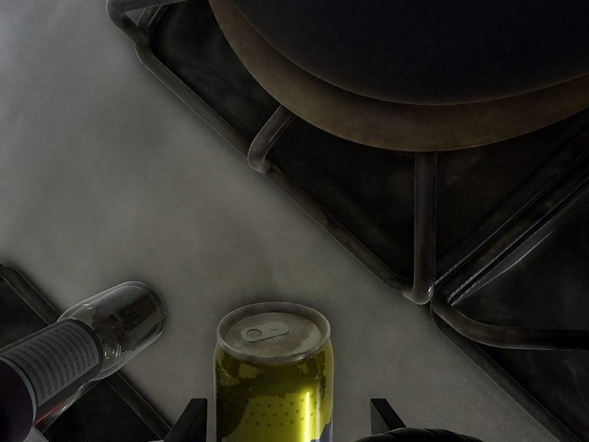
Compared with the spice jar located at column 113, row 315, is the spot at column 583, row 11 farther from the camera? no
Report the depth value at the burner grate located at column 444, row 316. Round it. 14 cm
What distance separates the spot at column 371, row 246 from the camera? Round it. 15 cm
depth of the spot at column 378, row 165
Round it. 16 cm
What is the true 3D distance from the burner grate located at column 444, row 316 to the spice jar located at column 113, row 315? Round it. 16 cm
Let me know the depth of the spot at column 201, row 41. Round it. 16 cm
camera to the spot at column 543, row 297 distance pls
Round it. 16 cm
